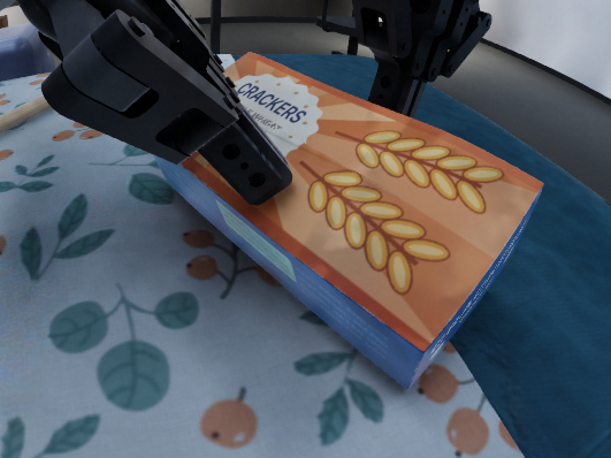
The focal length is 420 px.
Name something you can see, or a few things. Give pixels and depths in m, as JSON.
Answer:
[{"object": "wooden stick", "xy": [5, 124], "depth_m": 0.312}]

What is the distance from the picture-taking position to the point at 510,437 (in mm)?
146

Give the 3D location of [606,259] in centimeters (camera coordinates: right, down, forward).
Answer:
(22.4, 2.2, 26.0)

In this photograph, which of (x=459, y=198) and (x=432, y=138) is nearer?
(x=459, y=198)

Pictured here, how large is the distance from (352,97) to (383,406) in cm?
14.7

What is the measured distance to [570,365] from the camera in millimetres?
181

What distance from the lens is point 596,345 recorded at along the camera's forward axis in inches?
7.58

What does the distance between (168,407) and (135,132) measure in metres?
0.10

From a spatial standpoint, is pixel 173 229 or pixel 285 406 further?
pixel 173 229

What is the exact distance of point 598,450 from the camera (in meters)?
0.14

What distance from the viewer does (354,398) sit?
0.519 feet

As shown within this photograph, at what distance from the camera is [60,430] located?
0.13 meters

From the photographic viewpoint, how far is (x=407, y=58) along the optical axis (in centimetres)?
19.3

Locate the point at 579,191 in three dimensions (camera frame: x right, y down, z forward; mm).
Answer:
(259, -35, 343)

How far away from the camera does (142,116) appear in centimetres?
9.8

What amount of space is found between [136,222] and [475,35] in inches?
9.01

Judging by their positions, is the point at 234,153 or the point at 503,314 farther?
the point at 503,314

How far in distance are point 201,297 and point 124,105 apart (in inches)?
4.70
